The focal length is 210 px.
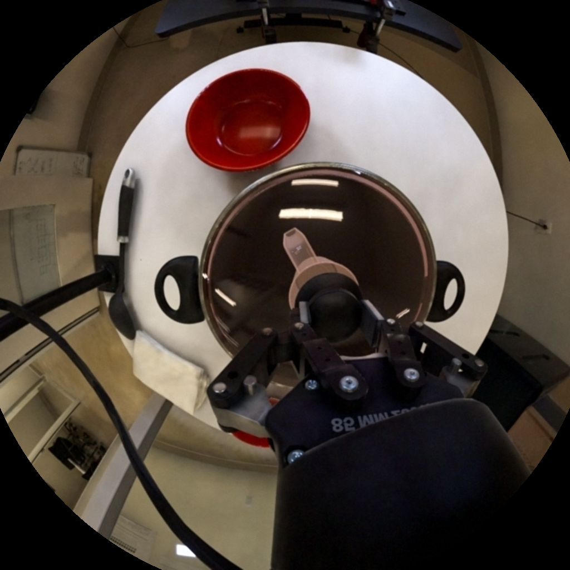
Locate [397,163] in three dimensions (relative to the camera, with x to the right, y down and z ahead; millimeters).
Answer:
(174, -188, 264)

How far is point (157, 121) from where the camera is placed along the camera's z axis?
0.24 meters

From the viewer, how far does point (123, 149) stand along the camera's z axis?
0.839ft

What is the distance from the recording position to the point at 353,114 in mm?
242

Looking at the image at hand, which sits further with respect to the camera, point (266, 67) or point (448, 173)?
point (448, 173)

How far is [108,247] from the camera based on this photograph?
313 millimetres

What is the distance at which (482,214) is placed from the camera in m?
0.27

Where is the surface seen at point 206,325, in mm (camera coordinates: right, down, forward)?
(-137, 72, 353)

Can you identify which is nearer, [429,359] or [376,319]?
[429,359]

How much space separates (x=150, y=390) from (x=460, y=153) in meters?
2.17

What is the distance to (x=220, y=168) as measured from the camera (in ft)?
0.74

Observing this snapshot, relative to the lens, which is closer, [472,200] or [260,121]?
[260,121]

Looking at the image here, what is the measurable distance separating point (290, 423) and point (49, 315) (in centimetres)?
151.3

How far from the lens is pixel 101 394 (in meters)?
0.06

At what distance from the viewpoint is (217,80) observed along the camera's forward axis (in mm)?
183

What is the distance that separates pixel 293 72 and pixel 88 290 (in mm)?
499

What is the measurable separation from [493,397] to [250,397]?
79.8 cm
